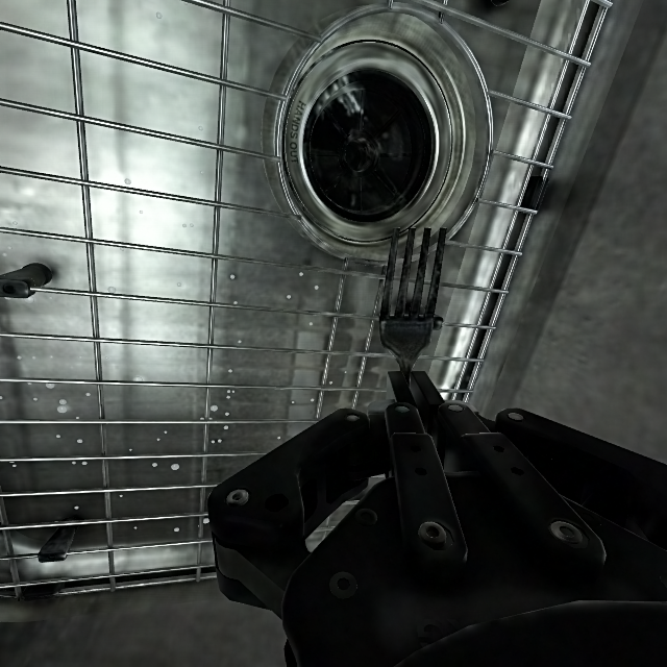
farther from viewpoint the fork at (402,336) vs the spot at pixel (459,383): The spot at pixel (459,383)
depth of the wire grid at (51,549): 23.3 cm
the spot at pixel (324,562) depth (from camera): 6.8 cm
